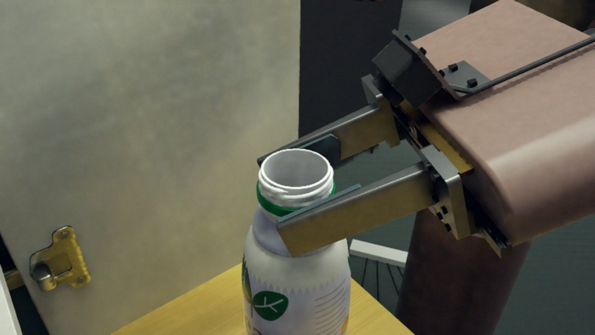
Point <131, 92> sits 324 millimetres from the camera.
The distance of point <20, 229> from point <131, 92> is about 121 millimetres.
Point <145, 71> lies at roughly 323 millimetres from the camera.
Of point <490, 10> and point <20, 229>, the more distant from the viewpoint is point <20, 229>.
